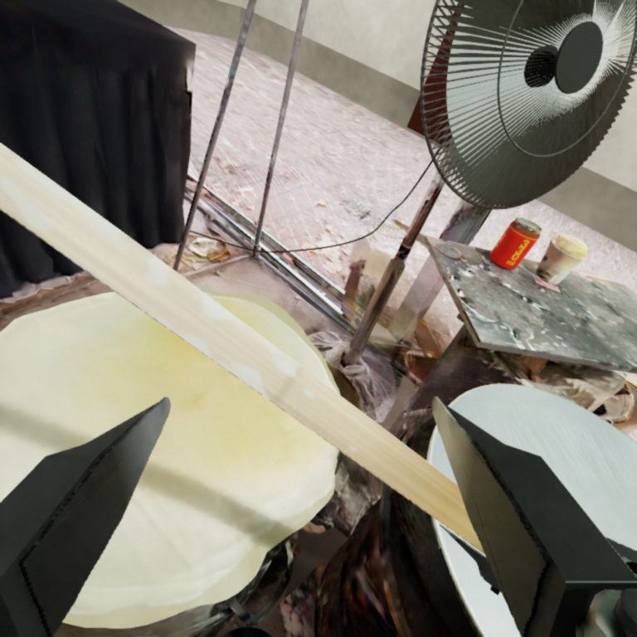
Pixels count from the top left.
Query: What's the depth to the beige container @ (567,245) (meters)? Leave out the unit.
Result: 0.808
Query: What's the depth to the crumpled debris @ (205,244) (meters)? Leave out the unit.
Result: 1.976
Query: What's the depth to the red can @ (525,231) (meters)? Leave out the unit.
Result: 0.787
